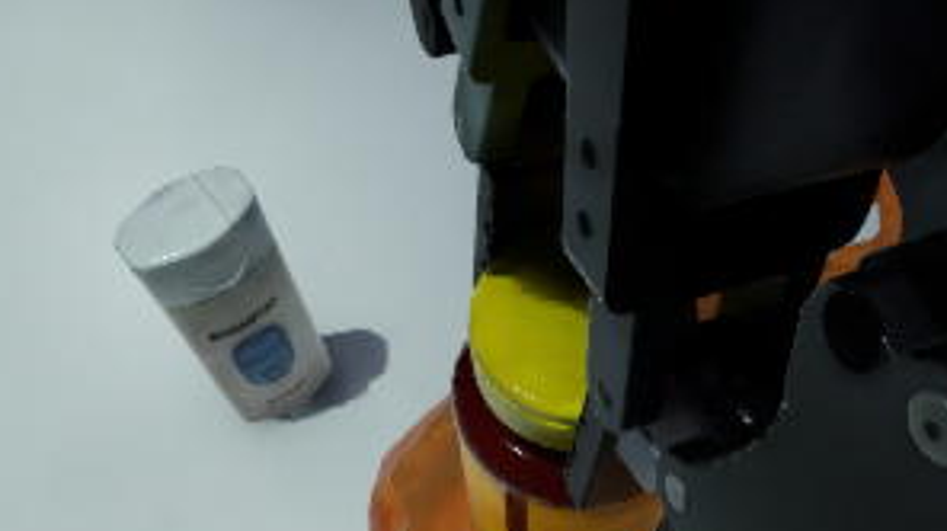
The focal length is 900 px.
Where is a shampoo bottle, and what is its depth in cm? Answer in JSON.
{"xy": [257, 353], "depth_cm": 33.5}
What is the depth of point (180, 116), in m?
0.46
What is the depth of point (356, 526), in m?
0.36
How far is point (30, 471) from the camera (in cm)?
38.0
